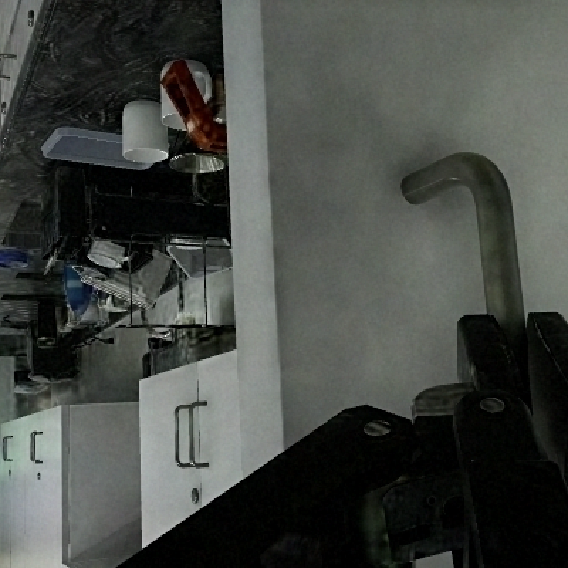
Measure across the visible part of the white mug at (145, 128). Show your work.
True size ≈ 11.5 cm
Edge pixels: (145, 99), (145, 161)
Apparent size = 161 − 99 = 62 px
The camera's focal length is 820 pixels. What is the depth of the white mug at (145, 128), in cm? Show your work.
Depth = focal length × true size ÷ apparent size = 820 × 11.5 ÷ 62 = 152.1 cm
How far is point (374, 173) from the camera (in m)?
0.19
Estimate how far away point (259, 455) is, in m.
0.17
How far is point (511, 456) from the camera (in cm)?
11.3
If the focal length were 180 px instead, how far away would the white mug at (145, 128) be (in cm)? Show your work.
Depth = focal length × true size ÷ apparent size = 180 × 11.5 ÷ 62 = 33.4 cm
